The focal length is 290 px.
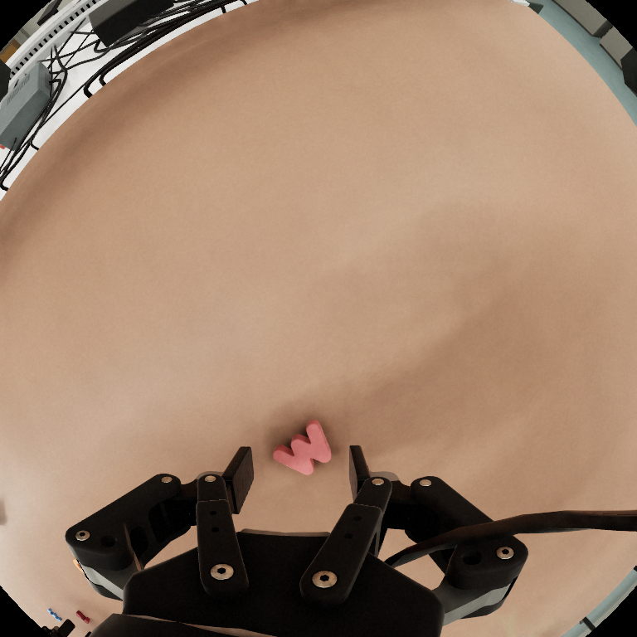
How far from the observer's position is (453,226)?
161 mm

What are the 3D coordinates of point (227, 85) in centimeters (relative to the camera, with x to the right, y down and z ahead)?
(-7.1, -18.1, 16.3)

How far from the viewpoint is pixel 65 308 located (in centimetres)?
16.2

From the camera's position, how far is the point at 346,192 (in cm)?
16.2

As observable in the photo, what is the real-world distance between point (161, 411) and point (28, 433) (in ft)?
0.626

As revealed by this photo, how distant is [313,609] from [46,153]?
0.388m

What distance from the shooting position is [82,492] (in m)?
0.161

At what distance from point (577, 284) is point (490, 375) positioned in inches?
4.48

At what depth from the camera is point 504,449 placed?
160mm

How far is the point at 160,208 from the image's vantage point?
0.531ft

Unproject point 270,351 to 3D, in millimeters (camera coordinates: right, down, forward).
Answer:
(-27, 19, 161)

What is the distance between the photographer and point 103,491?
0.527 feet

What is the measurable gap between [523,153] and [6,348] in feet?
1.657

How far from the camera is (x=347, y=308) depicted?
161 millimetres
